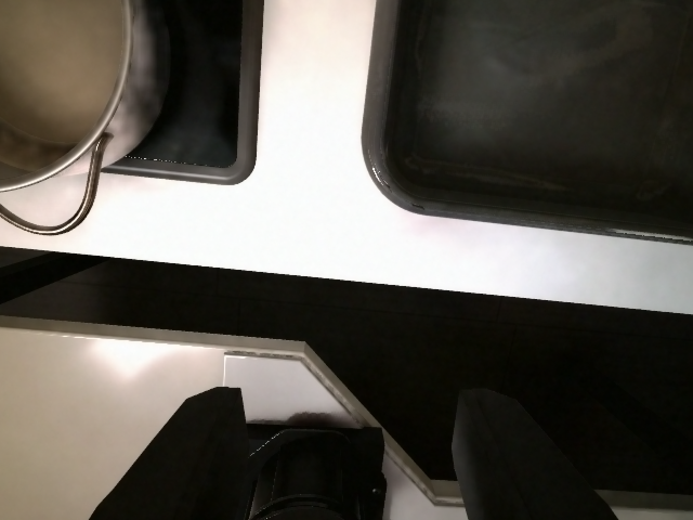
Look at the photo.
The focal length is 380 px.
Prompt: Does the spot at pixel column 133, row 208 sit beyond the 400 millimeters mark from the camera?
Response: no

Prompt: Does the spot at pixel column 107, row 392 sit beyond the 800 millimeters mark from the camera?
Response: no

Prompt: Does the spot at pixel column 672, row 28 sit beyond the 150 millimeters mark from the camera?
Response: yes

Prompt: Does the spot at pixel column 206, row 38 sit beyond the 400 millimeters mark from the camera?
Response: no

